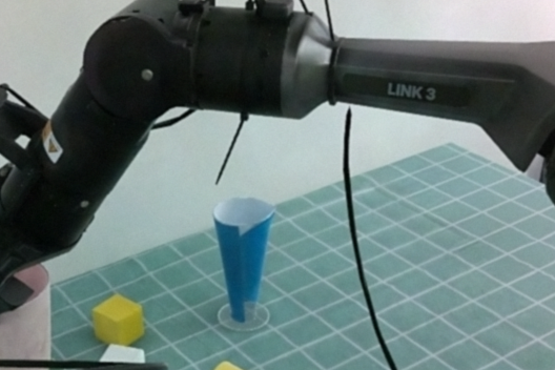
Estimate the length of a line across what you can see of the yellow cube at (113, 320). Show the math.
Actual size ≈ 4.8 cm
Edge pixels: (93, 323), (142, 318)
Size in pixels = sqrt((142 - 93)^2 + (323 - 318)^2) = 49 px
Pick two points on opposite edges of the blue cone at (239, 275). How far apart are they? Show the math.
Actual size ≈ 13.3 cm
Edge pixels: (236, 331), (244, 196)
Size in pixels = sqrt((244 - 236)^2 + (331 - 196)^2) = 135 px
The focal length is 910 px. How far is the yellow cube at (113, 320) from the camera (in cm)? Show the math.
Distance = focal length * actual size / size in pixels = 910 * 4.8 / 49 = 89.1 cm
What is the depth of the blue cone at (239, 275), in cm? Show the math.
Distance = focal length * actual size / size in pixels = 910 * 13.3 / 135 = 89.7 cm
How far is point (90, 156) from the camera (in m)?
0.538
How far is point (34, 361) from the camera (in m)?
0.471
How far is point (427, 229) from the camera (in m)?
1.027
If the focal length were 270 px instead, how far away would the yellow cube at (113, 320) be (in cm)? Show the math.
Distance = focal length * actual size / size in pixels = 270 * 4.8 / 49 = 26.4 cm
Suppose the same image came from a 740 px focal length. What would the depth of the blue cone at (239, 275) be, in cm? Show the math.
Distance = focal length * actual size / size in pixels = 740 * 13.3 / 135 = 72.9 cm
